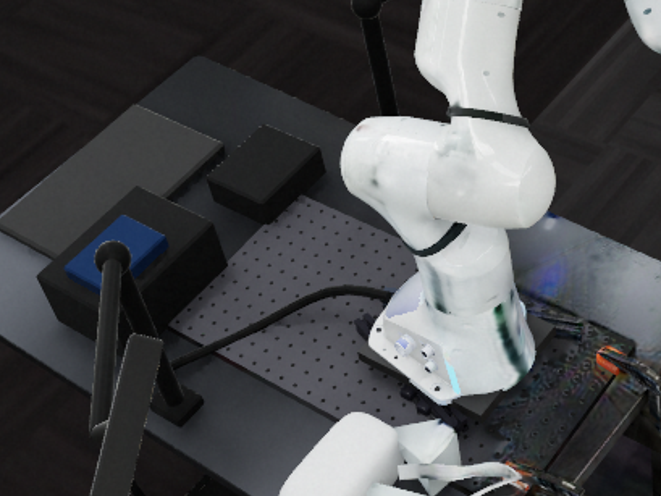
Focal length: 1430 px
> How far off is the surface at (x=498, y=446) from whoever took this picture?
180cm.
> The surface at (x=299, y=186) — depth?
218cm.
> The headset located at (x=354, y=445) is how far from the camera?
175cm.
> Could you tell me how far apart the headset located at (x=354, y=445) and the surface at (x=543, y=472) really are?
23cm.
